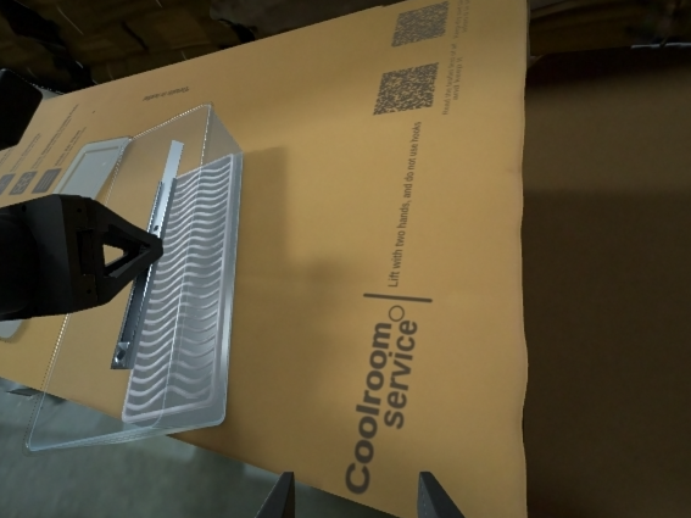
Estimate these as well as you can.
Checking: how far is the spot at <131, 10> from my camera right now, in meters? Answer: 1.375m
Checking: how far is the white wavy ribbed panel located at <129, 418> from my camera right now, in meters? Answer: 0.295m
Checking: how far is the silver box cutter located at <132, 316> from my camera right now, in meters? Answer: 0.295m
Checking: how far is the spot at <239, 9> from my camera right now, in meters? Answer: 1.185m
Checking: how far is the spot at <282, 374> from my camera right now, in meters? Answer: 0.270m
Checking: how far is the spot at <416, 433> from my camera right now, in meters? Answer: 0.221m
